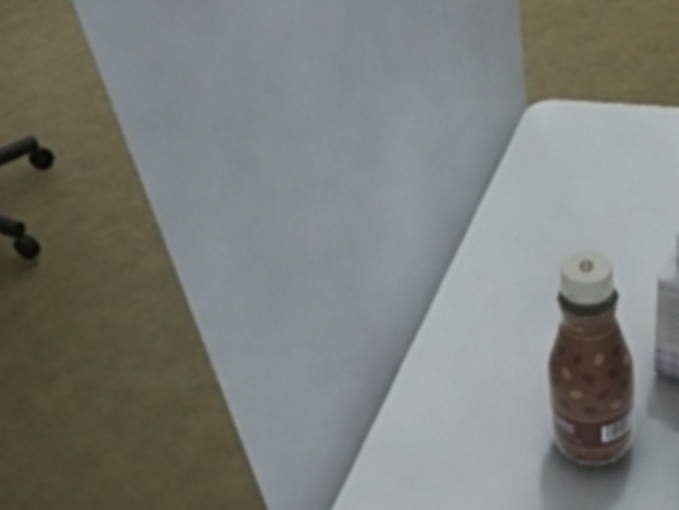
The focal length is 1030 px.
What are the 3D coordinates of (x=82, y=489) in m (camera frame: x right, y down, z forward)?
(-0.440, 0.401, 1.785)

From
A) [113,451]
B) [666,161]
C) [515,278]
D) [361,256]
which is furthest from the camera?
[113,451]

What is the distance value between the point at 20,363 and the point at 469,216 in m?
1.381

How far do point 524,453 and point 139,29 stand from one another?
1.374 feet

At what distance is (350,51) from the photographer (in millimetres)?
664

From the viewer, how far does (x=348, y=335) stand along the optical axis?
0.714 metres

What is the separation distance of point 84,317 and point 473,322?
1449mm

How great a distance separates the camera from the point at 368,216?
0.721 metres

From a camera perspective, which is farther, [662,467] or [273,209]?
[662,467]

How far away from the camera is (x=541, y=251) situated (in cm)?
89.0

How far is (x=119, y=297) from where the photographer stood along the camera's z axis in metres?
2.170

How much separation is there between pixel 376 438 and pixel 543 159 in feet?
1.198

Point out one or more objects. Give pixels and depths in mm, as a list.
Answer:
- brown coffee bottle (607, 372): 647 mm

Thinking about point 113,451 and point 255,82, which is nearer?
point 255,82

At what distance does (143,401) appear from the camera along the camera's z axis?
192.1 centimetres

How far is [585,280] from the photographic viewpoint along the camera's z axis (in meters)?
0.612

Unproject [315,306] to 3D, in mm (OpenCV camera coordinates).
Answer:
(-15, 33, 660)

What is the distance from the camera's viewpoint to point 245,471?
1745 mm
